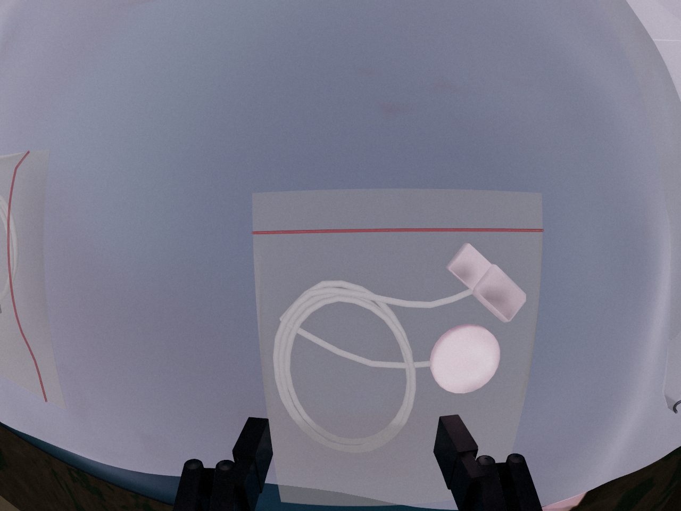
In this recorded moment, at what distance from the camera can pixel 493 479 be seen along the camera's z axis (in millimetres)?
69

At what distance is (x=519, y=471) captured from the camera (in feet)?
0.229

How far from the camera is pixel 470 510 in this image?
0.230 ft

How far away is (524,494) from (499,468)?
17 millimetres

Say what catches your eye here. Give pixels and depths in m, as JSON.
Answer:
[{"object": "filled zip bag", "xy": [459, 289], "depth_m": 0.109}]

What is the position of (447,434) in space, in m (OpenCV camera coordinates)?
(0.036, 0.060, 0.093)

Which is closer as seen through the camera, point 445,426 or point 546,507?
point 445,426

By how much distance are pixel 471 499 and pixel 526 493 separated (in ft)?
0.058

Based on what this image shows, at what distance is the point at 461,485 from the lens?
76mm

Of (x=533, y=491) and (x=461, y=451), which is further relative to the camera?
(x=461, y=451)

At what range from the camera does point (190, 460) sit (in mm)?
77

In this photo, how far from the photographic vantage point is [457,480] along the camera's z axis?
0.079 meters

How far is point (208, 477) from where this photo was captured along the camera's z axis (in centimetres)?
7.5

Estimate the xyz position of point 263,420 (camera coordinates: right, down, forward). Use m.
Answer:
(-0.027, 0.058, 0.102)

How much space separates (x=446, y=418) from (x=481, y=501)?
0.039 m

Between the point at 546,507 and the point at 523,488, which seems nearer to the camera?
the point at 523,488

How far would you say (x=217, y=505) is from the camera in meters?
0.062

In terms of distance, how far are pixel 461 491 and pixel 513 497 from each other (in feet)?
0.054
